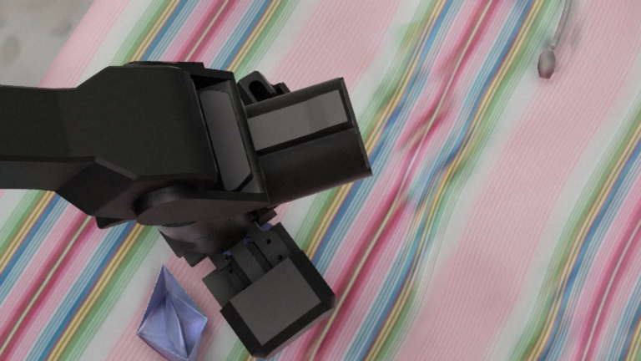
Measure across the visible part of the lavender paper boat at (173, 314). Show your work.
Actual size ≈ 4.2 cm
Opposite edges: (147, 305), (206, 327)
Size in the image = sqrt((206 - 147)^2 + (327 - 305)^2) = 63 px
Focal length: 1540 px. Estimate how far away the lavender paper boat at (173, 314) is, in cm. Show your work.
Depth = focal length * actual size / size in the image = 1540 * 4.2 / 63 = 102.7 cm
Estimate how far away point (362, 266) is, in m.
1.057
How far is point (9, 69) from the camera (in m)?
1.550
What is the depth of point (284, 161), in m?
0.811
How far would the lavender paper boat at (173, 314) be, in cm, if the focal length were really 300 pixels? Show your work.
Depth = focal length * actual size / size in the image = 300 * 4.2 / 63 = 20.0 cm
